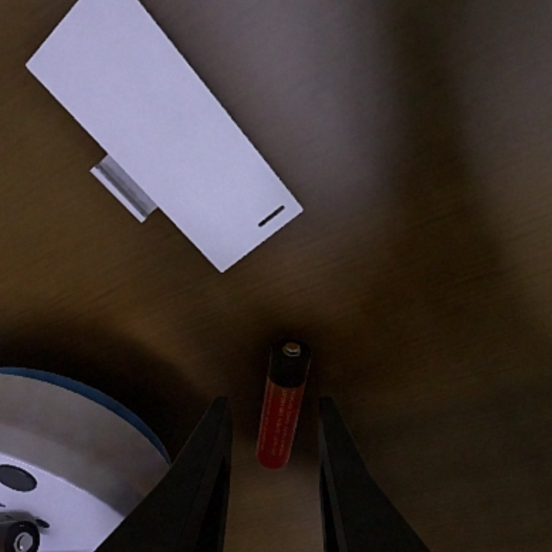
Q: Compute the depth of the red battery at [273, 423] in camera coordinates. Give it in inches.
A: 5.1 in
Q: What's the depth to the white battery cover at [193, 173] (inches)?
A: 4.2 in
Q: Out of the spot at pixel [355, 80] and the spot at pixel [339, 307], which one is the farther away?
A: the spot at pixel [339, 307]
Q: Which is nearer to the camera, would you say: the spot at pixel [44, 172] or the spot at pixel [17, 301]?
A: the spot at pixel [44, 172]
Q: Please compute the straight-line distance between the white battery cover at [193, 173] and the red battery at [273, 423]. Give it in inches.
A: 2.7 in
Q: Quick one: depth of the spot at pixel [29, 433] (inches)?
A: 4.2 in
